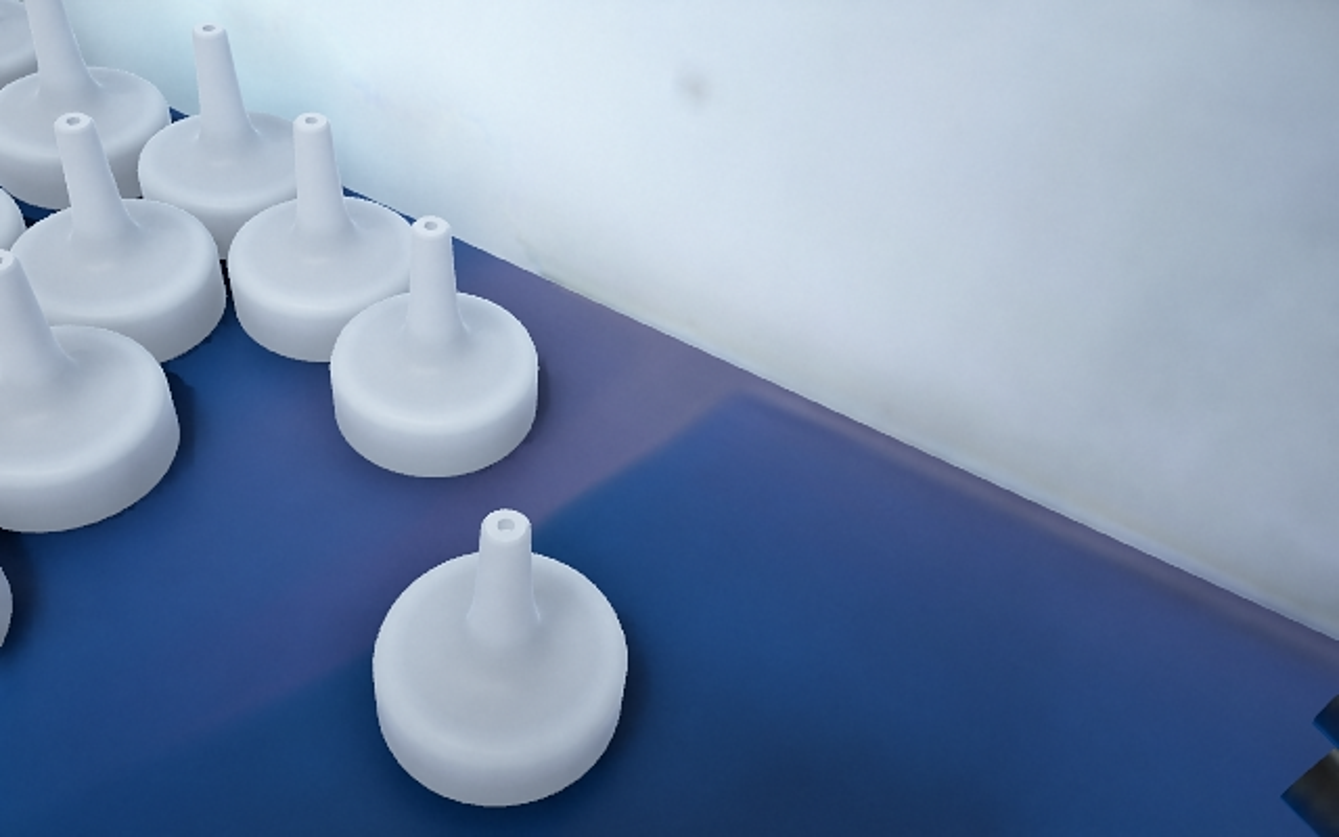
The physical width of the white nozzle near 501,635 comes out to 3 cm.
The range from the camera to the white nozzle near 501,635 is 14 cm.
